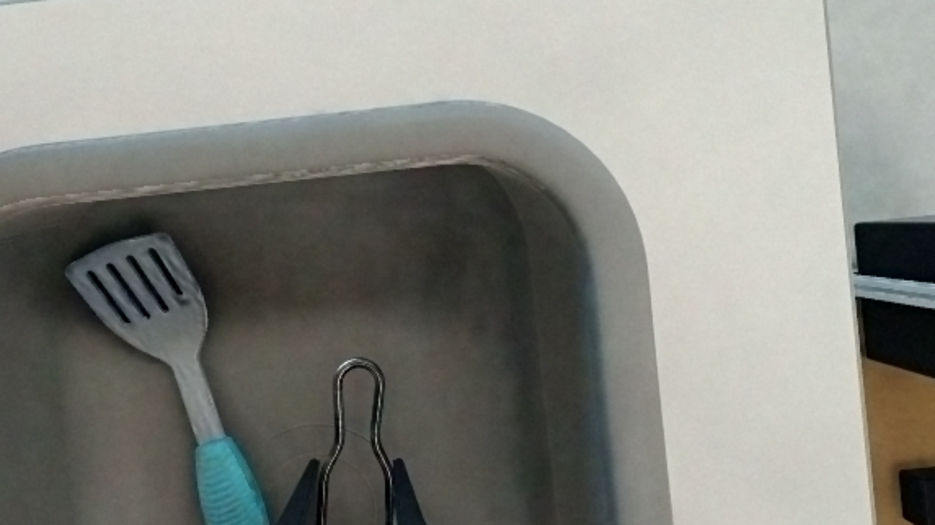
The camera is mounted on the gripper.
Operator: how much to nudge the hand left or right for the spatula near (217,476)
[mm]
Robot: Left by 48 millimetres
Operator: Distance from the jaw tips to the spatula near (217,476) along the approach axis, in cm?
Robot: Approximately 2.1 centimetres
